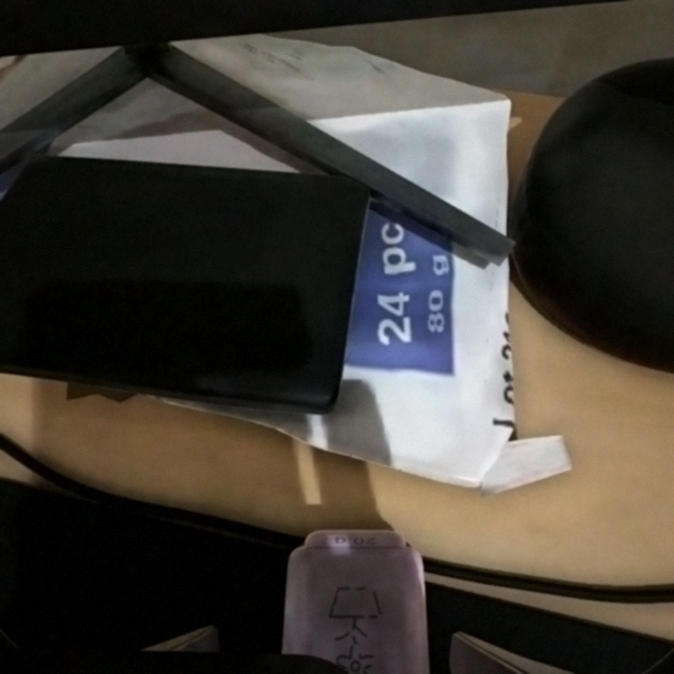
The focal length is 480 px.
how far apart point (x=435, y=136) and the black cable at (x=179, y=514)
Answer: 238mm
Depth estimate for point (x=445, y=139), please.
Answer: 277mm
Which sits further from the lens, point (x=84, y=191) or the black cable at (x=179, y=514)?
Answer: Point (x=84, y=191)
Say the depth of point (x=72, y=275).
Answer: 194mm
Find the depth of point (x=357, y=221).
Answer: 215mm
